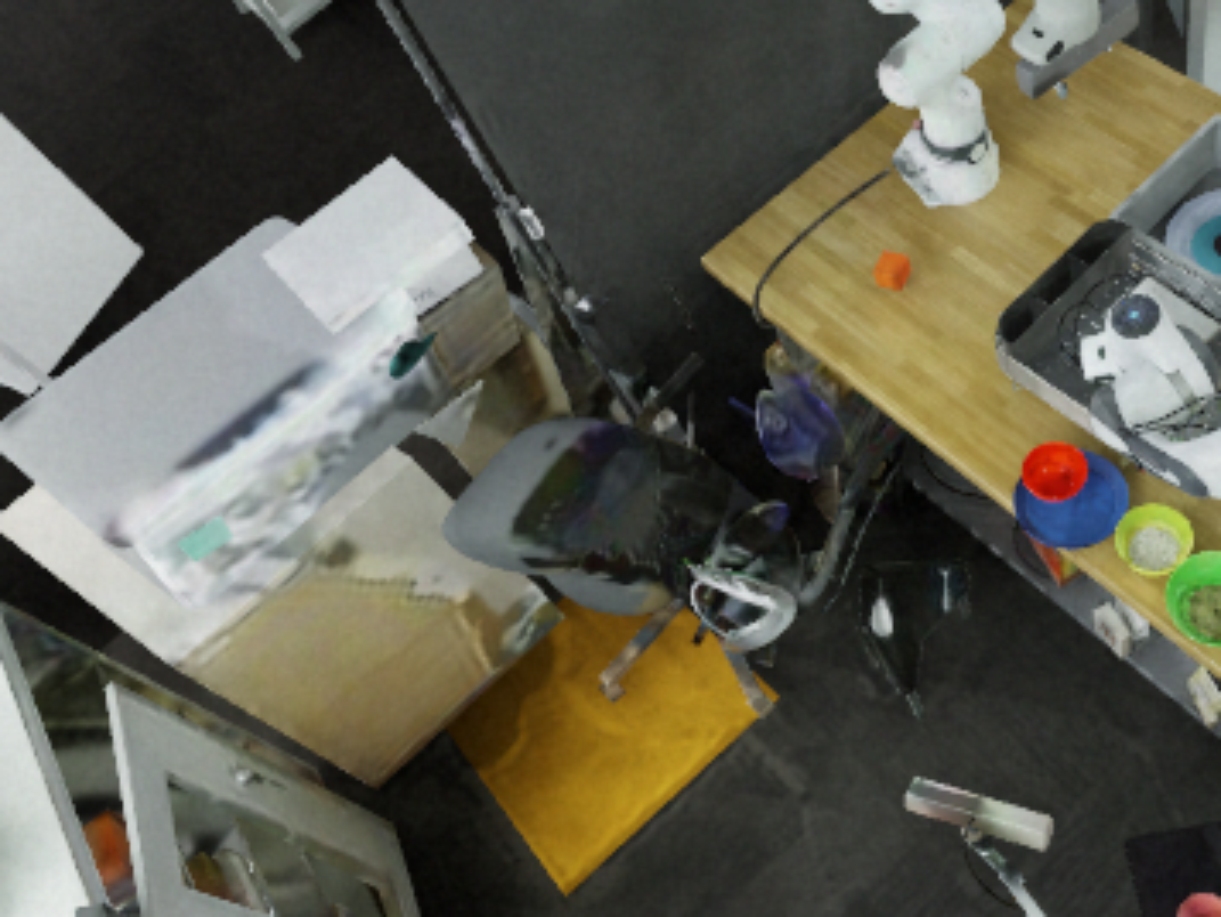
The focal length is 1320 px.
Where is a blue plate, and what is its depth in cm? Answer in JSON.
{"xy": [1103, 504], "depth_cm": 219.0}
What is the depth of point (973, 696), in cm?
287.4
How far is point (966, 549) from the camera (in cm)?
304.5
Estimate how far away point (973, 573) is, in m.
3.012
